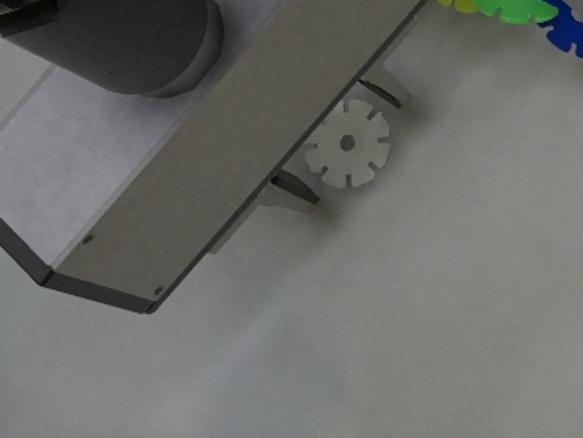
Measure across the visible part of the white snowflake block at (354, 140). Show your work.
Actual span ≈ 3.2 cm
Edge pixels: (322, 178), (380, 112)
Apparent span = sqrt((380 - 322)^2 + (178 - 112)^2) = 88 px
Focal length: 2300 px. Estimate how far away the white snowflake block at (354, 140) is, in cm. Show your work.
Depth = focal length * actual span / apparent span = 2300 * 3.2 / 88 = 83.6 cm
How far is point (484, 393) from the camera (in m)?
0.797
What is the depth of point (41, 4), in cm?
56.0
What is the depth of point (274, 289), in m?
0.827
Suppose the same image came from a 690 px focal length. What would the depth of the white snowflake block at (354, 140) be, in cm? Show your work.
Depth = focal length * actual span / apparent span = 690 * 3.2 / 88 = 25.1 cm
